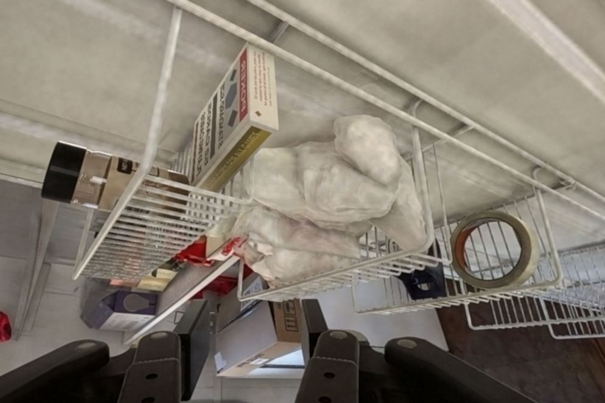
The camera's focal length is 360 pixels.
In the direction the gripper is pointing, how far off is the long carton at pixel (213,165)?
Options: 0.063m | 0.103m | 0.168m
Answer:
0.063m
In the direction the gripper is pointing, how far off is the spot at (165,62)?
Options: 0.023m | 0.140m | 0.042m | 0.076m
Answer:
0.023m
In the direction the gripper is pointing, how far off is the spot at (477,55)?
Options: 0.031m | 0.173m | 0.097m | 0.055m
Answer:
0.097m
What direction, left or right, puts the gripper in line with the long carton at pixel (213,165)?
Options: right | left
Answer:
left
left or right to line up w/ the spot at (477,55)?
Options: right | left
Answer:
right
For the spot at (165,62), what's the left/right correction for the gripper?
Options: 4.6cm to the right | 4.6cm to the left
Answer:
4.6cm to the left
